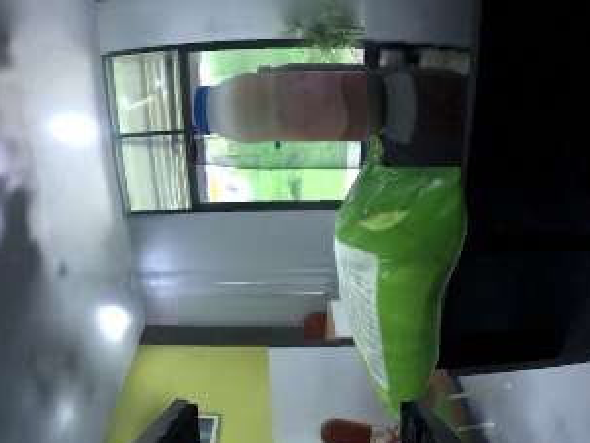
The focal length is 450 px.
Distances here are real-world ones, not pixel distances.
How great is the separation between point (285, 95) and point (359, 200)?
0.618 ft

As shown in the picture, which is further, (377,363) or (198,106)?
(198,106)

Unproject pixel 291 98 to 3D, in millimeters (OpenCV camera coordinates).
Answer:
(-3, -100, 354)

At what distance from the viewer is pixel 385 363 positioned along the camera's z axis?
0.199m

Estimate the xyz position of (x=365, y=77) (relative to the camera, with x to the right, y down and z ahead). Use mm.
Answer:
(59, -122, 361)

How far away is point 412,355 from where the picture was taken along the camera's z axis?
0.188 m

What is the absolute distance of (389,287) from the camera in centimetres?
18.4

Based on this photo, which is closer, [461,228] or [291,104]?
[461,228]

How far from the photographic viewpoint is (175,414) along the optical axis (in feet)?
0.353

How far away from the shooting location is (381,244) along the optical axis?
0.591ft

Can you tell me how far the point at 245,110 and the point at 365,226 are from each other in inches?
8.06

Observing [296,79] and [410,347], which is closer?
[410,347]

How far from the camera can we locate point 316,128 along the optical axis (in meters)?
0.366

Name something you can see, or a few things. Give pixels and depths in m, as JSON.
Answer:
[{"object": "green snack bag", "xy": [381, 283], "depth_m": 0.186}, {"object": "milk tea bottle", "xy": [318, 110], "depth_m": 0.356}]

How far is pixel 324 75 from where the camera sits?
362 millimetres

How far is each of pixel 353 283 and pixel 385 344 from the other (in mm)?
32

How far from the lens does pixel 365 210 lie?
18.7 cm
